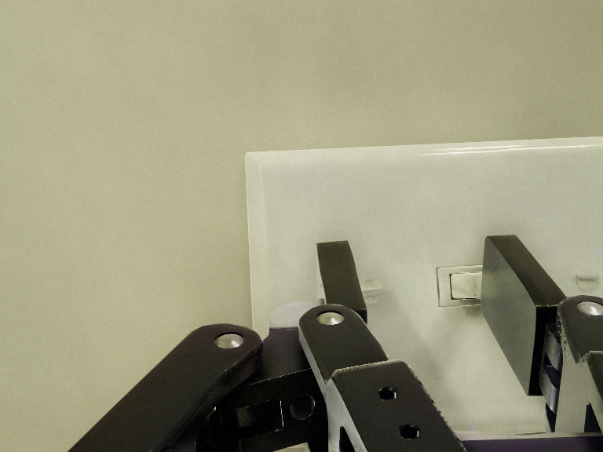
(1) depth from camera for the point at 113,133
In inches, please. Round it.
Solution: 8 inches
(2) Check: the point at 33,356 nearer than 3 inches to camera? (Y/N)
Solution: N
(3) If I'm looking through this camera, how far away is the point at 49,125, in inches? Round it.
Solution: 8 inches
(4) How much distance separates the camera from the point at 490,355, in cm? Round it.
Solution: 19 centimetres
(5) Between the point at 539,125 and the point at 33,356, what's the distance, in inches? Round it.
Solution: 6 inches
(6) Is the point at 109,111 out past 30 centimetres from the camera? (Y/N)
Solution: N
